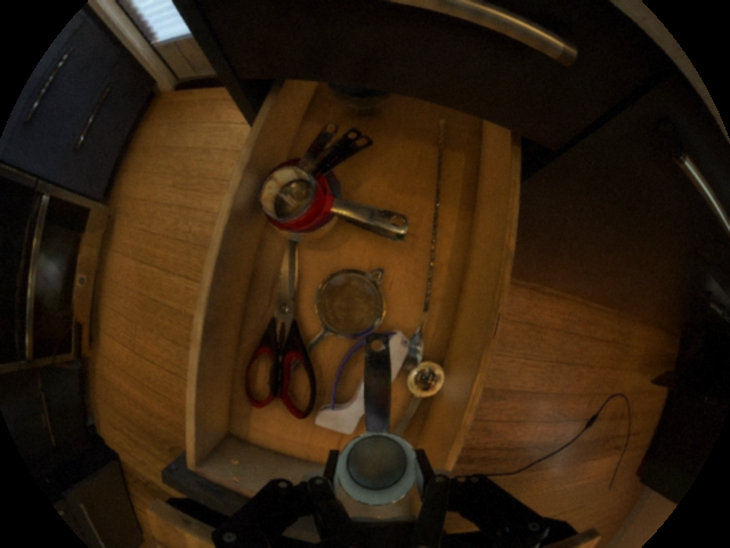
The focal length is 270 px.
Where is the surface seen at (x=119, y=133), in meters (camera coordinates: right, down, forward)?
(-1.192, -0.683, 0.776)

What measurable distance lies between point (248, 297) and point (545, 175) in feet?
1.196

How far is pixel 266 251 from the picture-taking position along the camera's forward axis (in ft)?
0.977

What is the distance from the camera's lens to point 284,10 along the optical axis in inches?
4.51

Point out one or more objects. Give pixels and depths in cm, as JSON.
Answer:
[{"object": "twisted bar spoon", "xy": [415, 352], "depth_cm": 28.4}]

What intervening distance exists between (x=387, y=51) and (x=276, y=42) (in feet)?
0.289

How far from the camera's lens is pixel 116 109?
2.287 feet

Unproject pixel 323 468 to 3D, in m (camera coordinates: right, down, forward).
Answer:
(-0.052, 0.242, 0.270)

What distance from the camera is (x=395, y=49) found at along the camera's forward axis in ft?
0.470

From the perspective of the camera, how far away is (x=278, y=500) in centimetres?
9.3

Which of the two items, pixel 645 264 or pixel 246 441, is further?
pixel 645 264

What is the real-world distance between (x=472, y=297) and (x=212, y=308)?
0.836ft

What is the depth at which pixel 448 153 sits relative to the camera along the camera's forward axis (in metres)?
0.311

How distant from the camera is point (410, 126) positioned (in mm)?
313

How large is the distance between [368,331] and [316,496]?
19.8cm

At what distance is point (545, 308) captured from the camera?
907 millimetres

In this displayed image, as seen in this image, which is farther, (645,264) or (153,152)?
(153,152)

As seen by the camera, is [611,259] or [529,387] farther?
[529,387]
